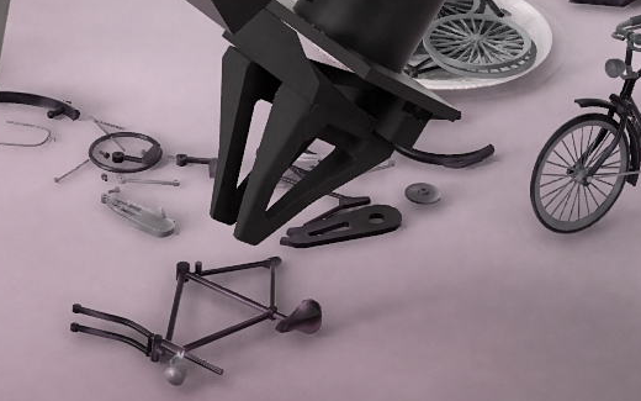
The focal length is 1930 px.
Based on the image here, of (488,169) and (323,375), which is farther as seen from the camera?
(488,169)

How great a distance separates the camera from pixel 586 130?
43.16 inches

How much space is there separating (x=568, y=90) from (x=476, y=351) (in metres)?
0.265

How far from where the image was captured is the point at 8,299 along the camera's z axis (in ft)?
3.063

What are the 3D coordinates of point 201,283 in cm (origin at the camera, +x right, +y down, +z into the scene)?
(-5.8, 4.0, 93.8)

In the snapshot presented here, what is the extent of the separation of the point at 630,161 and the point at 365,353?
196mm

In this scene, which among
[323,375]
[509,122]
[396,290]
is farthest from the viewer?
[509,122]

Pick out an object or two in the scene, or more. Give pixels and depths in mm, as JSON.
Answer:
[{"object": "loose wheel", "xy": [430, 49], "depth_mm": 1127}, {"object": "black mudguard", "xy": [448, 161], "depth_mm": 1052}]

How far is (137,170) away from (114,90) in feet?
0.295

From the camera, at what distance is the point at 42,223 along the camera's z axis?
3.247ft

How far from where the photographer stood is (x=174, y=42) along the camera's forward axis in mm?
1160

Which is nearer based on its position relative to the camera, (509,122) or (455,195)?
(455,195)

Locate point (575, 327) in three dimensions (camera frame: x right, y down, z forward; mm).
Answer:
(123, 61, 937)

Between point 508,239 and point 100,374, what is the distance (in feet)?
0.768

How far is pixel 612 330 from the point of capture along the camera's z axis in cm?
93.7

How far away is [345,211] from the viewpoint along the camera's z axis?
1.013 meters

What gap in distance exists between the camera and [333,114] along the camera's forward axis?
0.841 meters

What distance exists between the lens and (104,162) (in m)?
1.042
